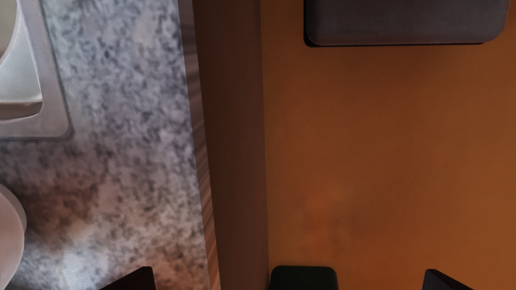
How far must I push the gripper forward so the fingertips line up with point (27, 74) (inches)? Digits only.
6.7
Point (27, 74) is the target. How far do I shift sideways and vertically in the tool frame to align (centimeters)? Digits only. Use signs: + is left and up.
19.9, 4.8
